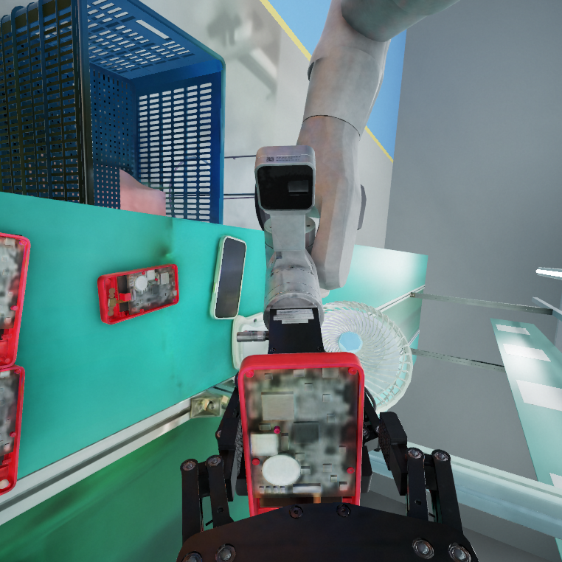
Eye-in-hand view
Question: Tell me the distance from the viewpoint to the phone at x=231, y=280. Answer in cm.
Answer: 66.2 cm

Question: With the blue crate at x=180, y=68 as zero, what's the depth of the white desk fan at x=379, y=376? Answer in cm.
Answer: -58.4 cm

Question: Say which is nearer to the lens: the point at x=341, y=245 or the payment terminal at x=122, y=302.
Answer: The point at x=341, y=245

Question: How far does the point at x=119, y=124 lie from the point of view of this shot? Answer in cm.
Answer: 124.0 cm

